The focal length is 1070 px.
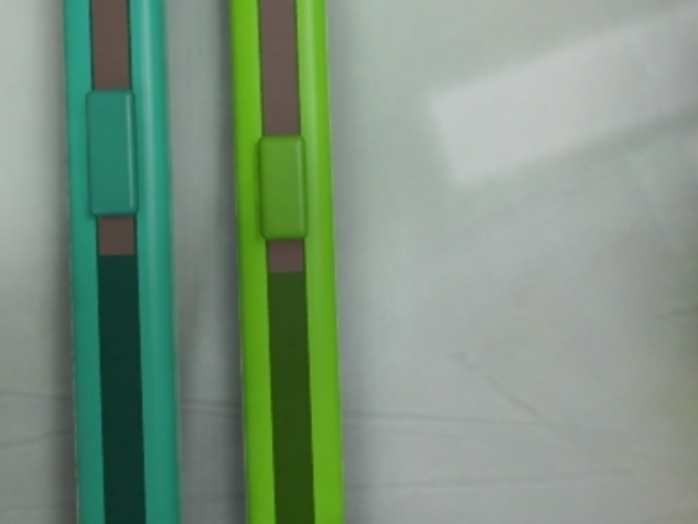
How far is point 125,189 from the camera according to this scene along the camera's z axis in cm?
13.6

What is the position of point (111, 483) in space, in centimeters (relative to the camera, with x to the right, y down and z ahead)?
(-3.1, 2.9, 13.9)

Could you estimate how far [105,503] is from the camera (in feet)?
0.46

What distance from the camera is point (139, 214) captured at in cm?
13.8

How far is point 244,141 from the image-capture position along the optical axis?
5.46 inches

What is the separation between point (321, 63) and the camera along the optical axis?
13.9 centimetres

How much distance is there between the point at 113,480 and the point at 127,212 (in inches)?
1.37

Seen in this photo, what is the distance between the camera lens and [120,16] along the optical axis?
0.451 feet

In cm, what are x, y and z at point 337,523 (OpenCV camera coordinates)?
(-0.2, 3.4, 14.1)

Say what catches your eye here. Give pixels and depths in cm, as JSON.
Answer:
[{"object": "teal utility knife", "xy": [125, 510], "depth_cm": 13.9}, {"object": "lime green utility knife", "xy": [292, 480], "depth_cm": 14.0}]

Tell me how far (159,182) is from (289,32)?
0.03 metres

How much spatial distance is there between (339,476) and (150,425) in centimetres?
2.6

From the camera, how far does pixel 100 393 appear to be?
0.14 m

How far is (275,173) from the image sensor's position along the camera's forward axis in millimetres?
136
